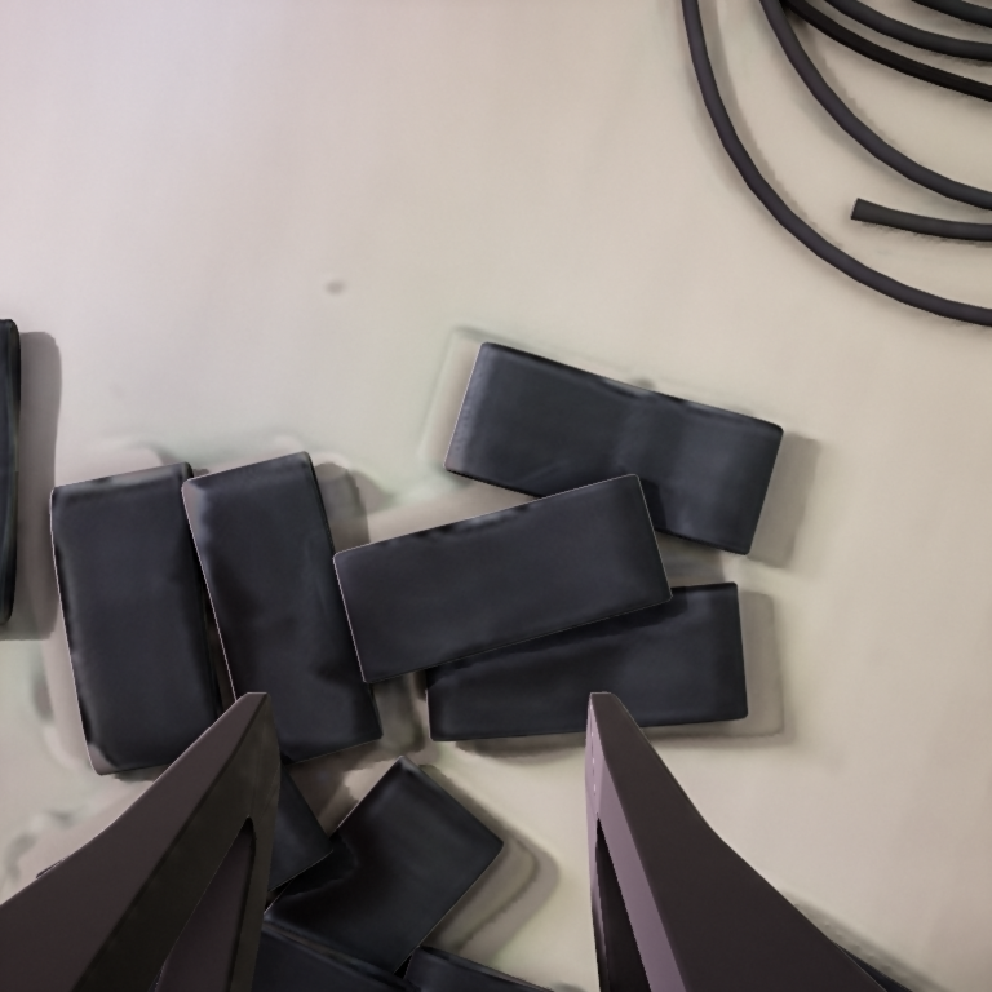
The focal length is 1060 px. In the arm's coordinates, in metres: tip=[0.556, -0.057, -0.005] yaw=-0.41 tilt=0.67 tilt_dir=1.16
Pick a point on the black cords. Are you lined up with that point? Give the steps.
Black cords: pixel (823, 25)
Going straight down, the gripper lands at: (450, 686)
Error right in the image ≈ 0.072 m
Error up in the image ≈ 0.126 m
Image right, in the arm's axes = (cos(yaw), sin(yaw)) = (cos(-0.41), sin(-0.41)) = (0.917, -0.399)
Image up, in the arm's axes = (-sin(yaw), cos(yaw)) = (0.399, 0.917)
Move = error right × image right + error up × image up = 0.072 × (0.917, -0.399) + 0.126 × (0.399, 0.917) = (0.116, 0.087) m
Goal = tip + move = (0.556, -0.057) + (0.116, 0.087) = (0.672, 0.030) m
Length of the move = √(0.116² + 0.087²) = 0.145 m
Lined up (within 0.02 m)? 0.145 ≥ 0.02, so no
